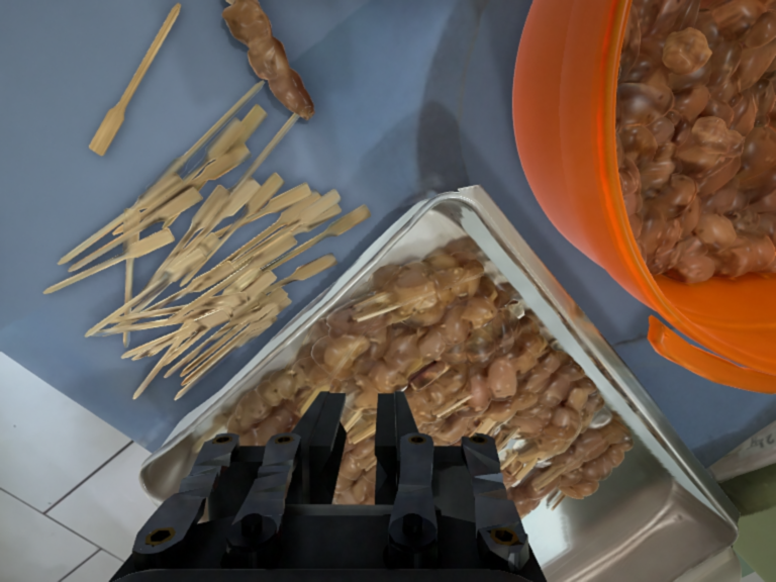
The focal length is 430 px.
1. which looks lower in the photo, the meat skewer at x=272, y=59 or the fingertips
the fingertips
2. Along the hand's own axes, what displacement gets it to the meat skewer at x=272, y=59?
left: 5.7 cm; up: 18.9 cm; forward: 7.8 cm
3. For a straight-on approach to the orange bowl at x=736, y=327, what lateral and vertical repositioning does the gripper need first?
right: 22.0 cm; up: 3.0 cm
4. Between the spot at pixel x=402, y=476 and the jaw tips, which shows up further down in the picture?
the spot at pixel x=402, y=476
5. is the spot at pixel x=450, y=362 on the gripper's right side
yes
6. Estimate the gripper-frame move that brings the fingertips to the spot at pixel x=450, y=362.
right: 6.1 cm; down: 1.2 cm; forward: 14.0 cm
